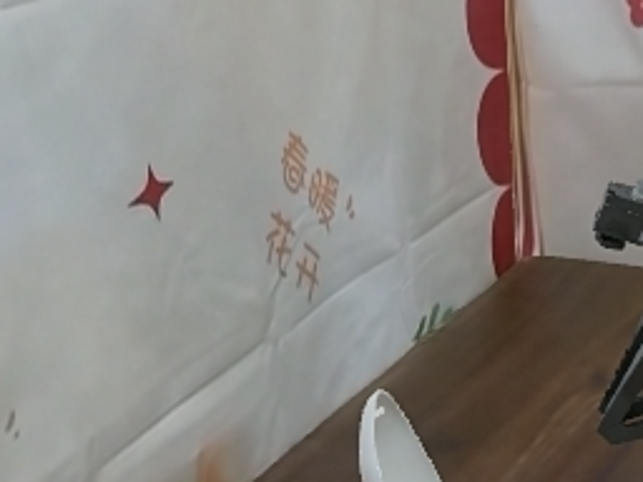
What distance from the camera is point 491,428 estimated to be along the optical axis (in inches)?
35.08

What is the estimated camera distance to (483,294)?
1.124 m

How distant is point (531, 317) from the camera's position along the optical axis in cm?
106.9

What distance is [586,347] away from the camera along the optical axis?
1.004 metres

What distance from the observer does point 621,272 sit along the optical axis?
45.17 inches

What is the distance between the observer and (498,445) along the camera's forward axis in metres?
0.866

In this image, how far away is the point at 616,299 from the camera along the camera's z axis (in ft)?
3.573

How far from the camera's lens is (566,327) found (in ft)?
3.423
